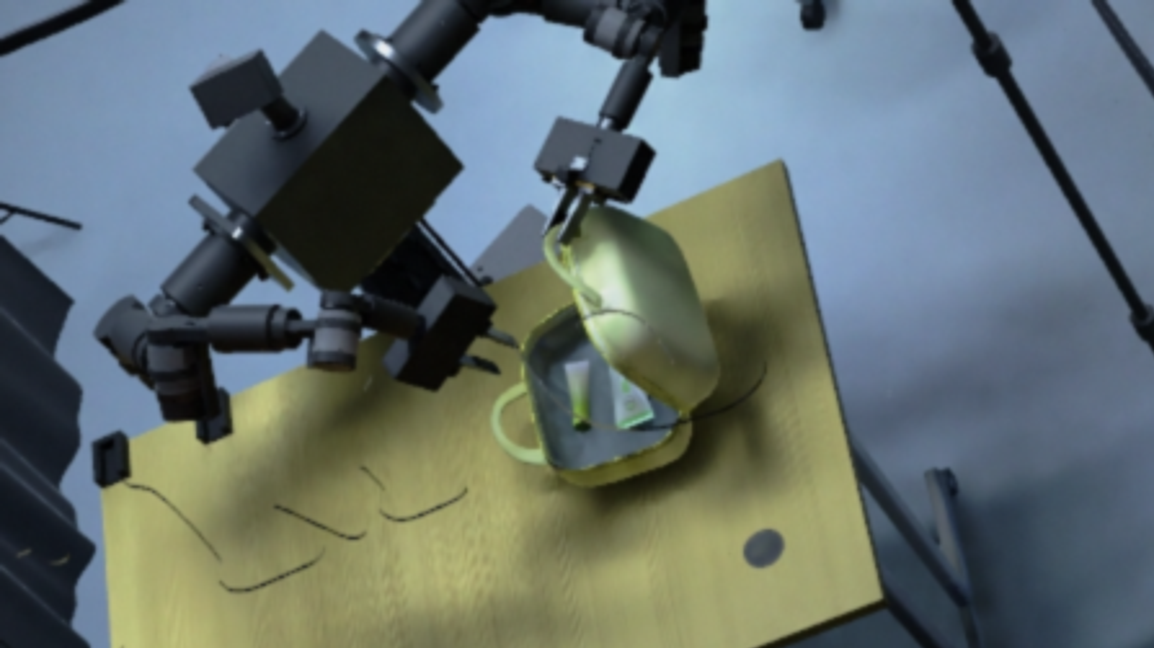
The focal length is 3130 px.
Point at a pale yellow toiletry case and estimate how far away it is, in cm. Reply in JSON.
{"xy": [620, 269], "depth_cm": 435.2}
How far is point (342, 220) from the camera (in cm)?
464.9
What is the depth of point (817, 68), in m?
5.805
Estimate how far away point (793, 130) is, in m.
5.756
